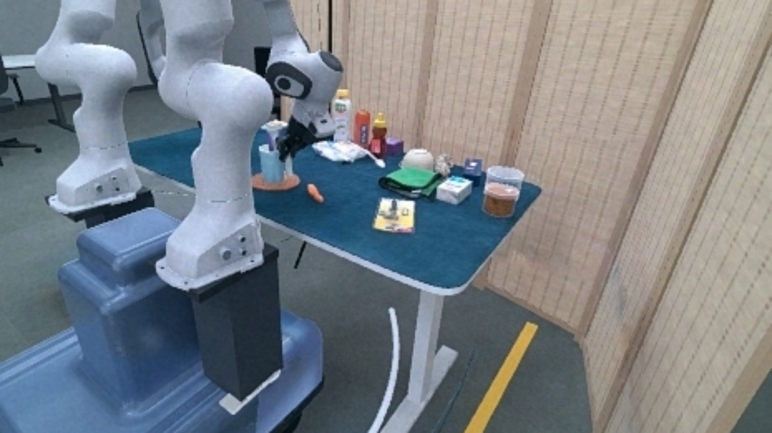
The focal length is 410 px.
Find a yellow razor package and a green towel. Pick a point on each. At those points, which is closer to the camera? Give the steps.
Yellow razor package: at (389, 213), depth ≈ 105.8 cm
Green towel: at (407, 180), depth ≈ 125.1 cm
Depths: 105.8 < 125.1
Closer to the camera: yellow razor package
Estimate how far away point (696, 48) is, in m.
1.22
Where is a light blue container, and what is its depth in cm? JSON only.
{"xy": [271, 171], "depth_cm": 122.9}
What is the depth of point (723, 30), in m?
1.06
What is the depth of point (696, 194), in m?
0.98
